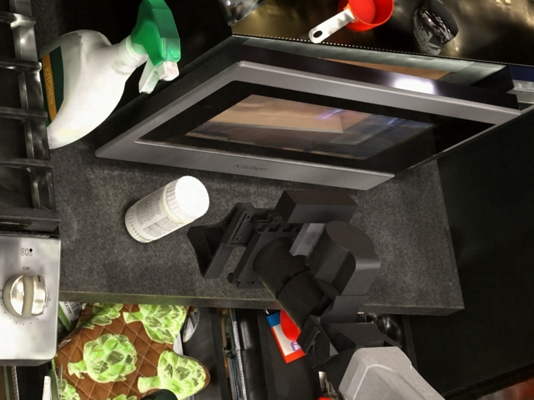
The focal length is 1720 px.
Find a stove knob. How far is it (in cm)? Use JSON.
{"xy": [23, 301], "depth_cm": 185.3}
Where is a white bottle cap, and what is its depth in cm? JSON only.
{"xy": [186, 194], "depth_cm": 200.4}
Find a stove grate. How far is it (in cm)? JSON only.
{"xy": [41, 216], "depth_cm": 187.7}
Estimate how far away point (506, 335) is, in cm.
234.6
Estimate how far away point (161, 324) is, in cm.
214.9
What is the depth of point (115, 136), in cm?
201.5
